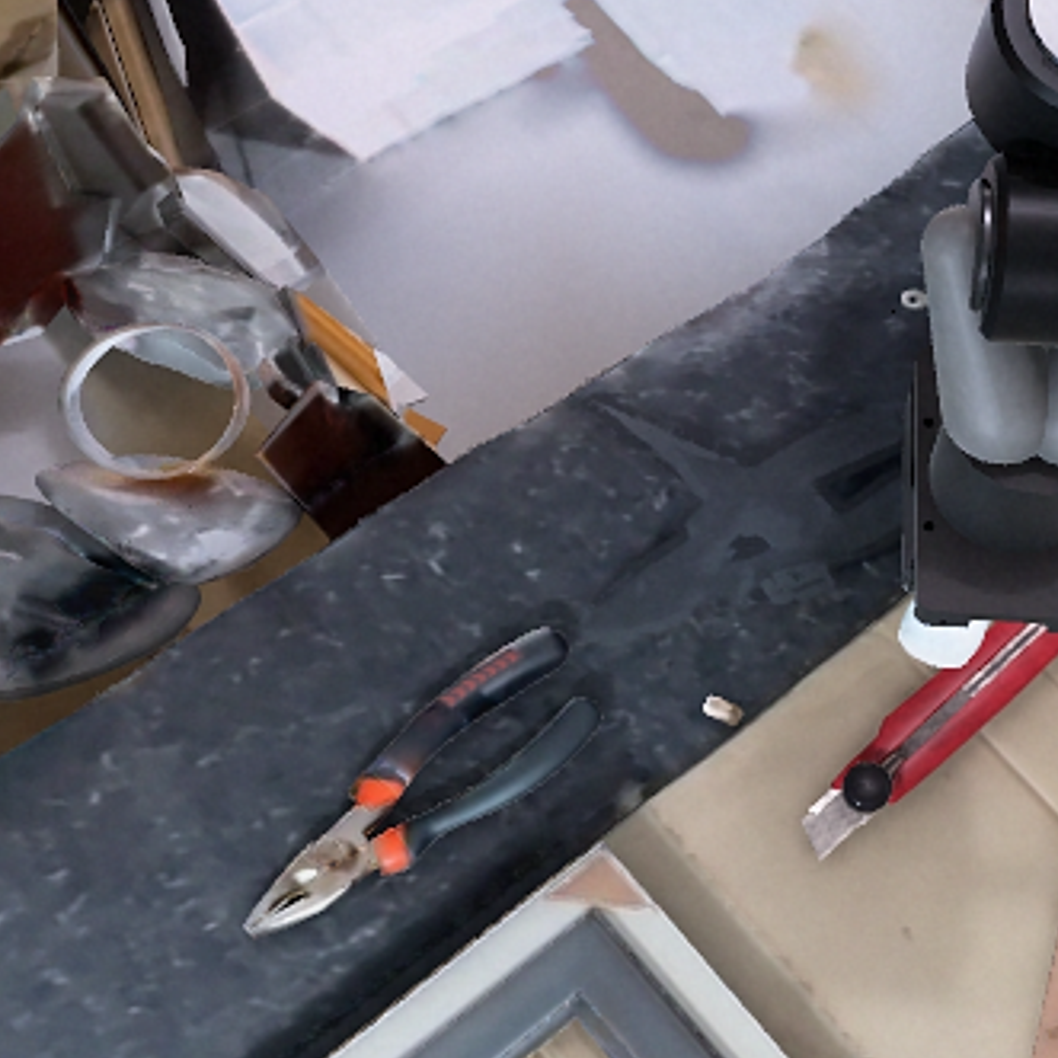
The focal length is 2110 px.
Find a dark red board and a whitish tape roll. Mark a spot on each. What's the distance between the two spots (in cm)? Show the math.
Dark red board: at (17, 209), depth ≈ 102.1 cm
Whitish tape roll: at (241, 410), depth ≈ 99.6 cm
Offset in the image plane ≈ 15.1 cm
Depth offset = 102.1 - 99.6 = 2.5 cm
Total distance = √(offset in the image plane² + depth offset²) = √(15.1² + 2.5²) = 15.3 cm
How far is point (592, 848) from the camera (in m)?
0.857
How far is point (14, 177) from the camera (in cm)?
100.7
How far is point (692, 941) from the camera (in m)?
0.867
